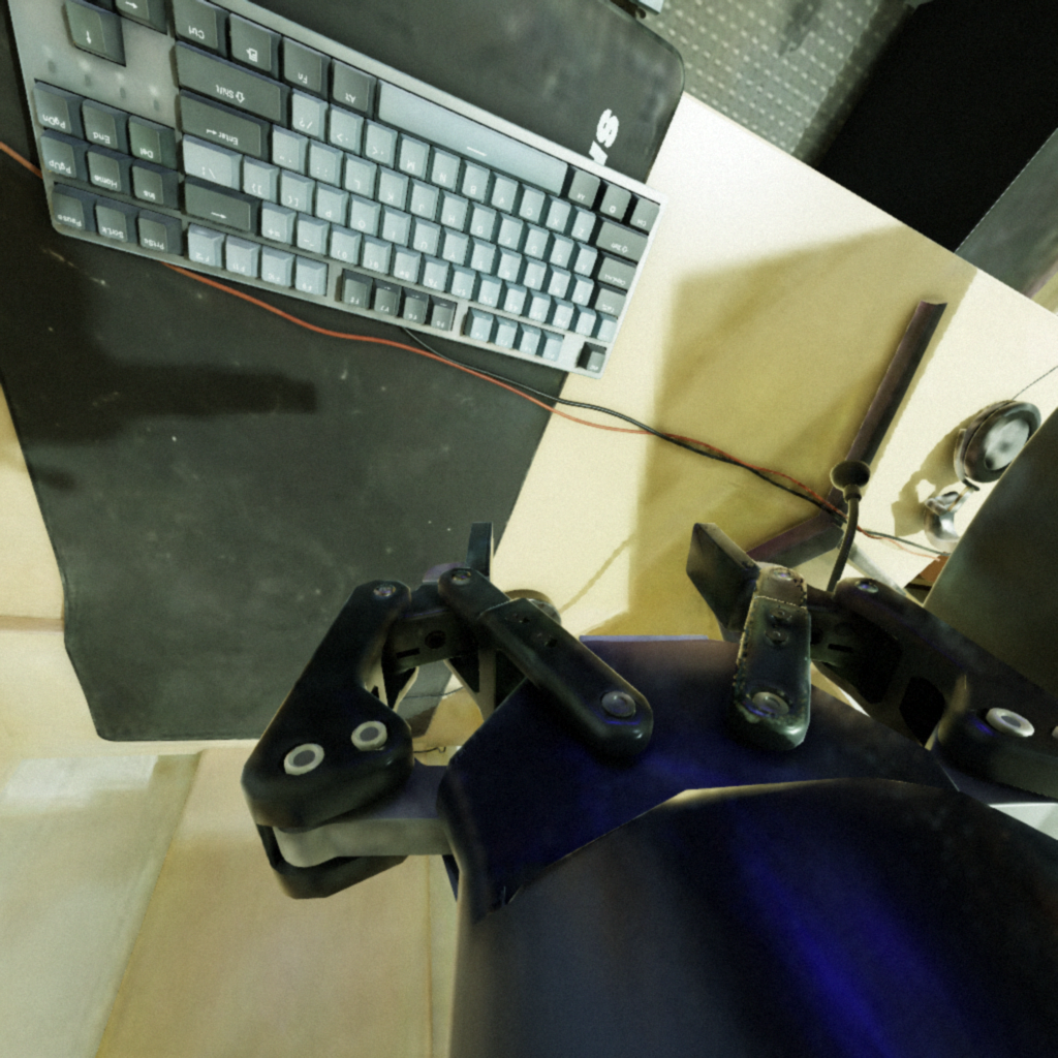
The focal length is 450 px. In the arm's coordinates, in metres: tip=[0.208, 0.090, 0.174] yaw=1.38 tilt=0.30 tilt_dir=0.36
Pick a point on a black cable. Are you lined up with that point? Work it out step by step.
Black cable: pixel (752, 470)
Where the gripper would land: (500, 346)
Error right in the image ≈ 0.293 m
Error up in the image ≈ -0.153 m
Image right, in the arm's axes = (cos(yaw), sin(yaw)) = (cos(1.38), sin(1.38)) = (0.190, 0.982)
Image up, in the arm's axes = (-sin(yaw), cos(yaw)) = (-0.982, 0.190)
Move = error right × image right + error up × image up = 0.293 × (0.190, 0.982) + (-0.153) × (-0.982, 0.190) = (0.206, 0.259) m
Goal = tip + move = (0.208, 0.090) + (0.206, 0.259) = (0.414, 0.349) m
Length of the move = √(0.206² + 0.259²) = 0.331 m
Lined up (within 0.02 m)? 0.331 ≥ 0.02, so no
